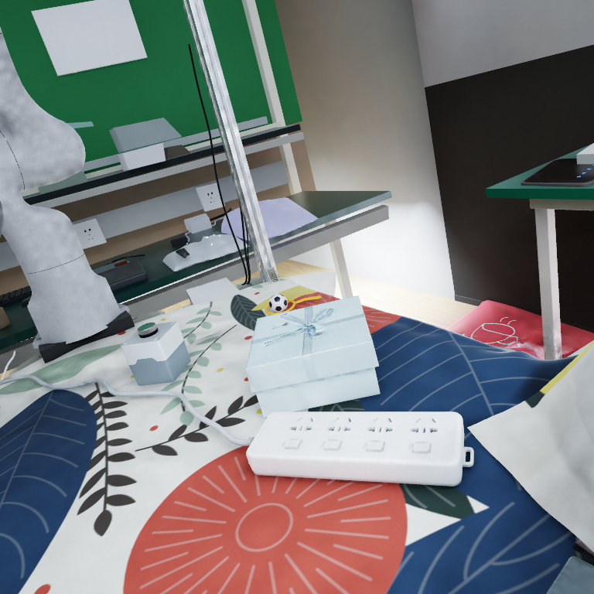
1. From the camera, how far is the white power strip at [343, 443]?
roughly 46.1cm
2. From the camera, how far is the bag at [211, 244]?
roughly 142.7cm
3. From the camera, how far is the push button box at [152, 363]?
roughly 73.2cm
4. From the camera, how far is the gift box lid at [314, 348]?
roughly 56.4cm
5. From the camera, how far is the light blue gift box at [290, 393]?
roughly 57.4cm
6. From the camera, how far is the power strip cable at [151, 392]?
roughly 70.8cm
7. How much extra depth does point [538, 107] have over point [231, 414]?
roughly 114.2cm
